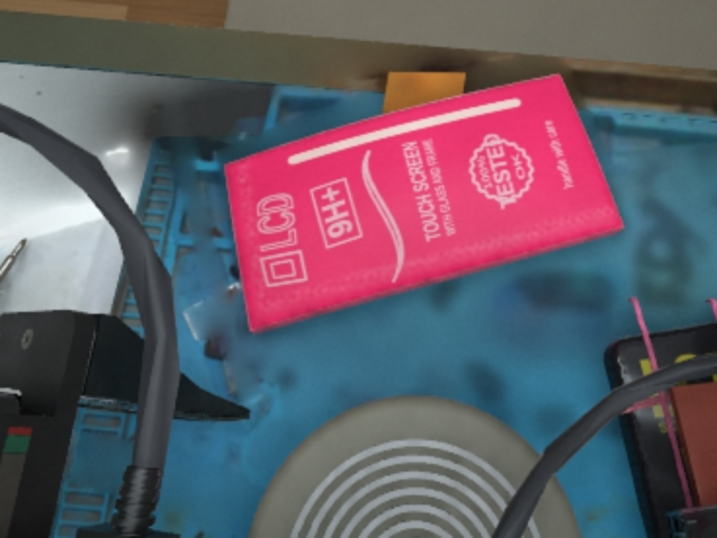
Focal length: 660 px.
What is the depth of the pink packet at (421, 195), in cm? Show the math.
Physical size ≈ 17.7 cm
Edges: (235, 247), (592, 148)
Apparent size = √((592 - 235)² + (247 - 148)²) = 370 px
Depth = focal length · physical size / apparent size = 660 · 17.7 / 370 = 31.6 cm
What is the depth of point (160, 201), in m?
0.326
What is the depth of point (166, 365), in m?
0.128
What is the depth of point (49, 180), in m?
0.330
